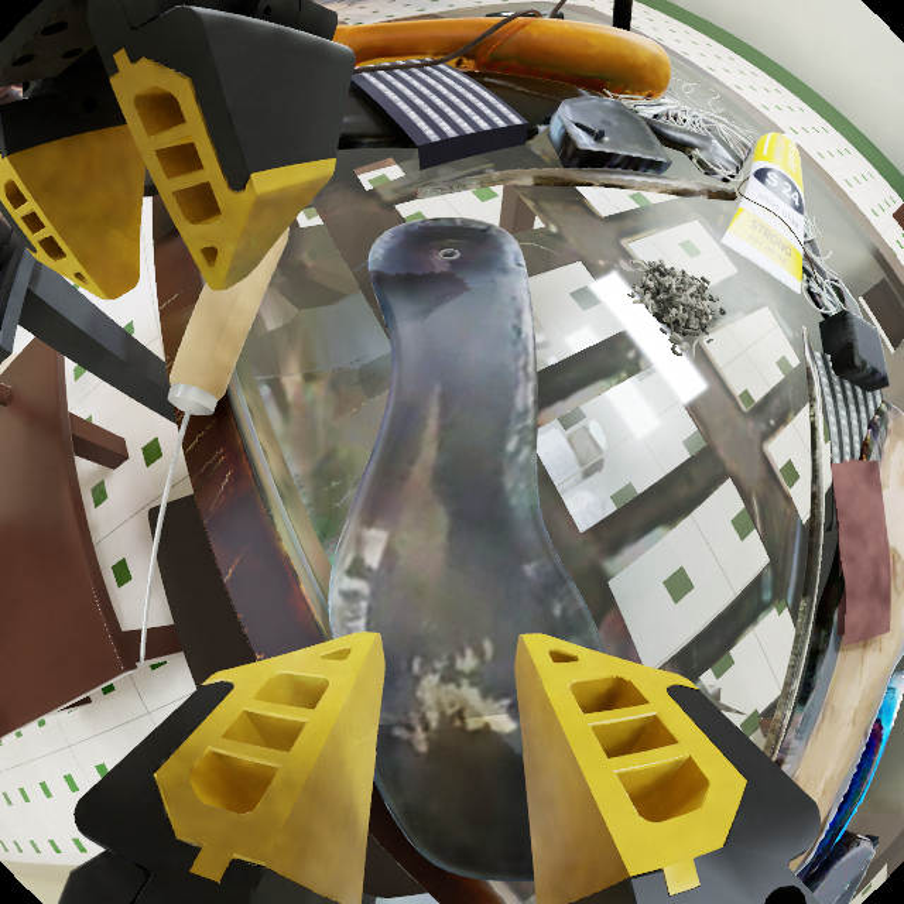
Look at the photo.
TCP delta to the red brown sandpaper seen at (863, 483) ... right 16.9 cm, then up 1.8 cm, then forward 3.7 cm
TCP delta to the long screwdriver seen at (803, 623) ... right 12.6 cm, then down 2.3 cm, then forward 0.9 cm
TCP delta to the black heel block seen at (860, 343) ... right 17.7 cm, then up 7.1 cm, then forward 6.3 cm
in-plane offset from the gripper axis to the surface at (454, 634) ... right 0.2 cm, then down 1.9 cm
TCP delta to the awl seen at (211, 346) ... left 7.8 cm, then up 5.8 cm, then forward 6.1 cm
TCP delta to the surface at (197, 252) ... left 5.7 cm, then up 8.6 cm, then forward 2.7 cm
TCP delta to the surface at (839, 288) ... right 21.0 cm, then up 9.7 cm, then forward 10.8 cm
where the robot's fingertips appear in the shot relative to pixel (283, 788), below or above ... above
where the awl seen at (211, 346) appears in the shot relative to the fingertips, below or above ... above
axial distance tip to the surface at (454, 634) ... 2.1 cm
